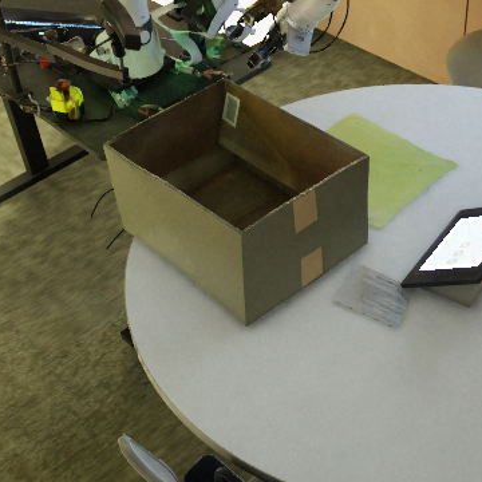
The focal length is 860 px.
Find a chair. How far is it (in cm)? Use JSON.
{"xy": [151, 465], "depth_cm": 141.6}
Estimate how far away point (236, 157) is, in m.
2.185
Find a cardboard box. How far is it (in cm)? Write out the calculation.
Position in the image: (237, 188)
Edge pixels: (151, 116), (337, 264)
Size in the image = sqrt((337 - 151)**2 + (264 - 116)**2) = 238 px
True size ~ 53.8 cm
Depth = focal length * true size / size in the image = 860 * 53.8 / 238 = 194.4 cm
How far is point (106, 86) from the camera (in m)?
2.289
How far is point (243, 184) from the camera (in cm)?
213.2
